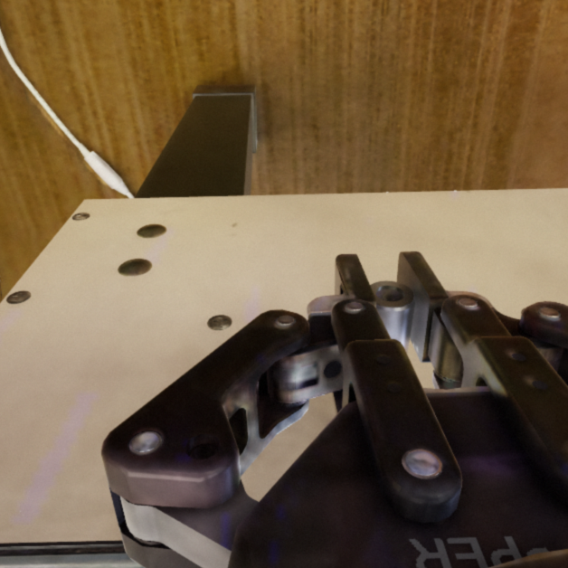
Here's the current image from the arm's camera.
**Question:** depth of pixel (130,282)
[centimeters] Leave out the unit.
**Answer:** 30

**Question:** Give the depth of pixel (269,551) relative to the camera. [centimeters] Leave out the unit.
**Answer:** 7

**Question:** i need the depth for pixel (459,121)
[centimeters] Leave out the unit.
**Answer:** 94

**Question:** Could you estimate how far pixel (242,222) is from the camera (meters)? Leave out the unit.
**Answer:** 0.37

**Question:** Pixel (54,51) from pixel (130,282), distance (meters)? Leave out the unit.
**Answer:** 0.76

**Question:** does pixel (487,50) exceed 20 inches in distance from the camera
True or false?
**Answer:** true

